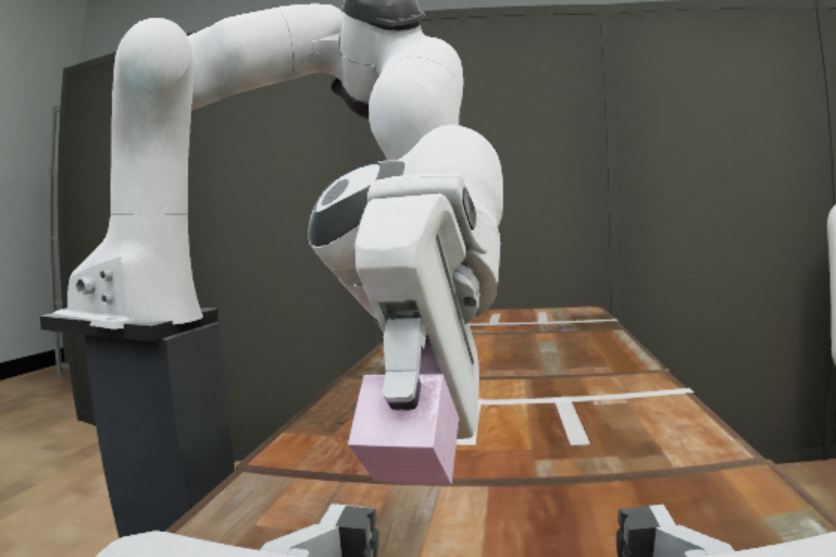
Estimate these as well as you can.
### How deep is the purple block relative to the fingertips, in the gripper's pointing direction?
The fingertips would come level with the purple block after a forward move of 130 millimeters.

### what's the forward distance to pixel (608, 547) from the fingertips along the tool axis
Only counting the approach direction, pixel (608, 547) is forward of the fingertip plane by 258 millimeters.

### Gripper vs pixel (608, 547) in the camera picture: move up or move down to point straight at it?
To point right at pixel (608, 547), the image-frame shift for the gripper is down.

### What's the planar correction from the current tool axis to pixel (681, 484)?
Aligning the claw with pixel (681, 484) in the gripper's frame takes 186 millimeters right and 175 millimeters down.

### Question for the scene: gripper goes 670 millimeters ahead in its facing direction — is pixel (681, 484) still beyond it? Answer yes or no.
no

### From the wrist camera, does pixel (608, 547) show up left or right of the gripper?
With the gripper as reference, pixel (608, 547) sits to the right.

